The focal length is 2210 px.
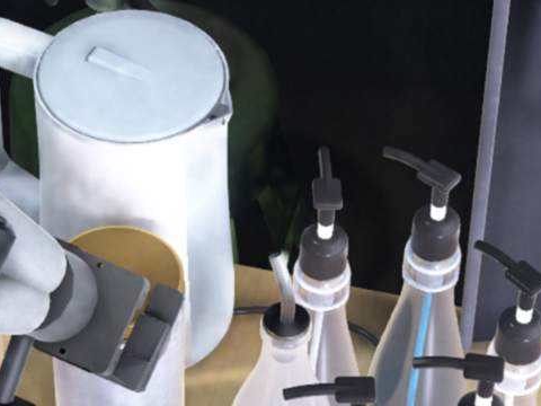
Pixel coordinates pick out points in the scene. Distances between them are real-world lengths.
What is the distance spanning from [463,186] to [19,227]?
1.890 m

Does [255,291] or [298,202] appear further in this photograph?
[298,202]

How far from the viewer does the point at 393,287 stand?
2.992 m

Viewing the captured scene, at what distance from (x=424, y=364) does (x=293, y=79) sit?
203.5 centimetres

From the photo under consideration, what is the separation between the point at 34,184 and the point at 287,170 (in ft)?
3.915

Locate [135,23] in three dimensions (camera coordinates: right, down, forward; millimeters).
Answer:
(-91, -122, 1502)

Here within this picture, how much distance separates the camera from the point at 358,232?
305.8 centimetres

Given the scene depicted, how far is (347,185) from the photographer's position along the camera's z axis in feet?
10.232

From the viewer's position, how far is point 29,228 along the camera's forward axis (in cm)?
128.7

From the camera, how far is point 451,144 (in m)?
3.179

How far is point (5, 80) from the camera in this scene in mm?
3243

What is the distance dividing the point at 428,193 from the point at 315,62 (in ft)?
0.985

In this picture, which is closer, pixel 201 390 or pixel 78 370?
pixel 78 370

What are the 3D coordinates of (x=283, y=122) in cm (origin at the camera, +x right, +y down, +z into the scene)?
(1.9, -11.7, 320.1)

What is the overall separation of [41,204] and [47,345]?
0.212m

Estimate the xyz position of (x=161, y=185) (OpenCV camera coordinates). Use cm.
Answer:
(-7.2, -1.2, 146.4)

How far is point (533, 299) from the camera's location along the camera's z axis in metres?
1.296

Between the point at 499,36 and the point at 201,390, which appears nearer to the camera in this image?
the point at 499,36

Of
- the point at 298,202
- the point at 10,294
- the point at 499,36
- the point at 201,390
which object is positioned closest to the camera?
the point at 10,294

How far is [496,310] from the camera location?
1.611m

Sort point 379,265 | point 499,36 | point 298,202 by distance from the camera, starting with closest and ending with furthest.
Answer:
point 499,36
point 298,202
point 379,265

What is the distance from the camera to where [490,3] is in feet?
10.235

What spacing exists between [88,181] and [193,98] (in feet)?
0.291
